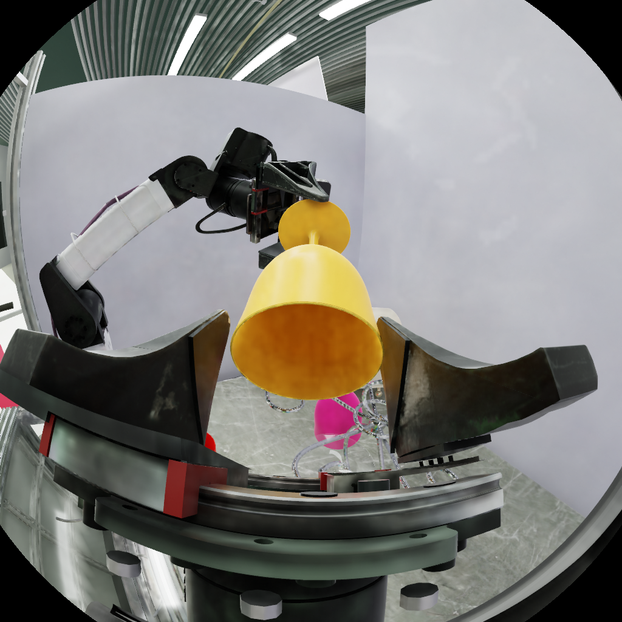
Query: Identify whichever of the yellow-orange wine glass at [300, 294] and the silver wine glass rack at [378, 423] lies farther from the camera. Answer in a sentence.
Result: The silver wine glass rack is further away.
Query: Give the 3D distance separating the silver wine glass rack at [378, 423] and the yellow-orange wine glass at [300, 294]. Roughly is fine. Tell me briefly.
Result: About 21 cm, straight-line.
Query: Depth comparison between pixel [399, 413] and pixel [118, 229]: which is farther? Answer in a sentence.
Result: Pixel [118, 229] is the more distant one.
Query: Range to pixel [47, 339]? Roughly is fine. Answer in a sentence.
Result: That's 3 cm.
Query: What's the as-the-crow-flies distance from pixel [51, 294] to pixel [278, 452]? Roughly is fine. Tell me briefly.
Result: About 55 cm.
